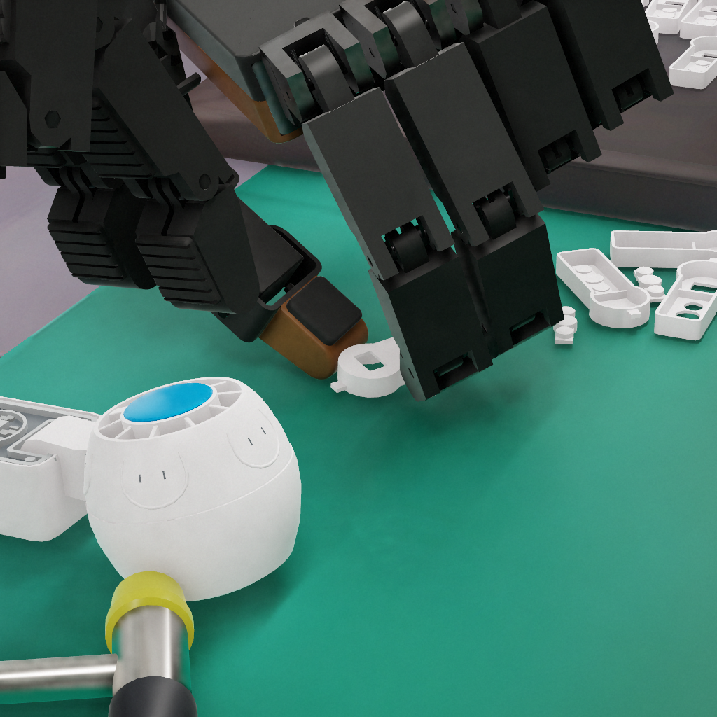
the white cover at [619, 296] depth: 856 mm
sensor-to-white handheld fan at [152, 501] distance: 641 mm
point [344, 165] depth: 703 mm
